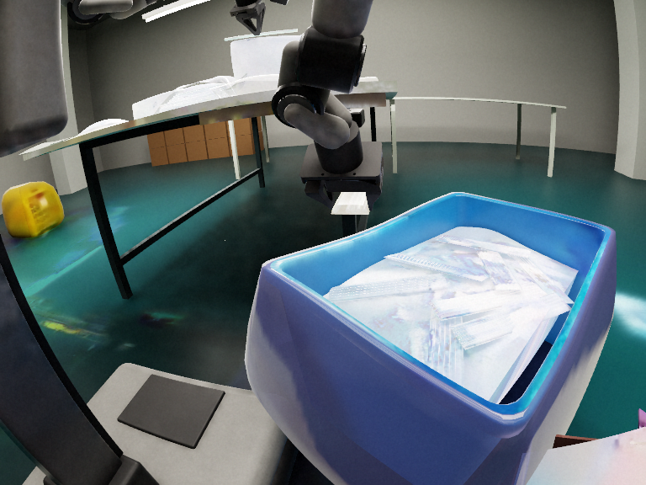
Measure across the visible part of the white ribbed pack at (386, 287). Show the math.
True size ≈ 22.0 cm
Endpoints: (328, 295), (445, 280)
Size in the image = √((445 − 328)² + (295 − 280)²) = 118 px
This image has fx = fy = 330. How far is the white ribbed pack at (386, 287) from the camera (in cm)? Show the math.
Depth = focal length × true size ÷ size in the image = 330 × 22.0 ÷ 118 = 61.5 cm
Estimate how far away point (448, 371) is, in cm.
40.4
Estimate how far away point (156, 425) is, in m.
0.523
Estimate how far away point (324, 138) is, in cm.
35.2
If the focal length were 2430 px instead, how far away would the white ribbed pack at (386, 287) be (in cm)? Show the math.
Depth = focal length × true size ÷ size in the image = 2430 × 22.0 ÷ 118 = 453.1 cm
